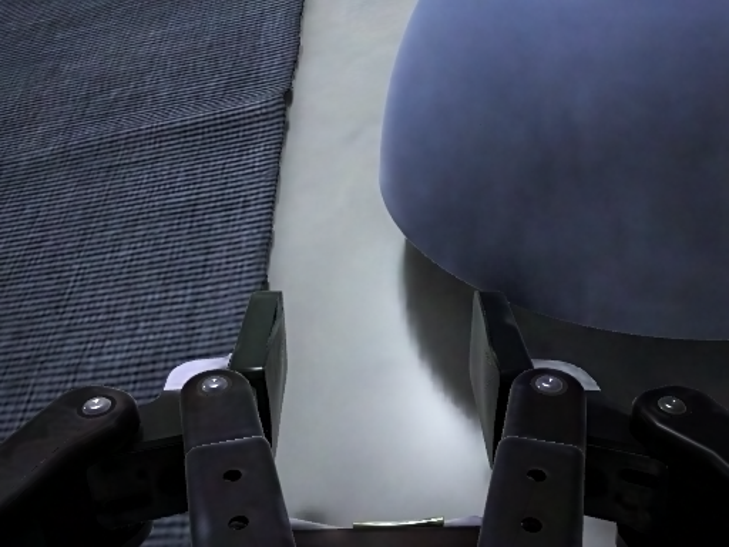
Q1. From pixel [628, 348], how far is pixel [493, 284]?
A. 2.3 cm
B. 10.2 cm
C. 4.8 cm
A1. C.

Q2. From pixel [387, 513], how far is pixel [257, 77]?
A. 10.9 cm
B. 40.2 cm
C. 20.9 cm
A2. C.

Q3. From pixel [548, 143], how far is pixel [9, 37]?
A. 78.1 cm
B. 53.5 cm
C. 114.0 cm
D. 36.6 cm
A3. D.

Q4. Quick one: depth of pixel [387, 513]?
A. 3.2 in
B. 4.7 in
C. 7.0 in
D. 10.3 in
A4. C.

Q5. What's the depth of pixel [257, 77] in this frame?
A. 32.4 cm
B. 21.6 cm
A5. A.

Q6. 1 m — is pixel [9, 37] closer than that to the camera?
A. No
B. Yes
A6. B.

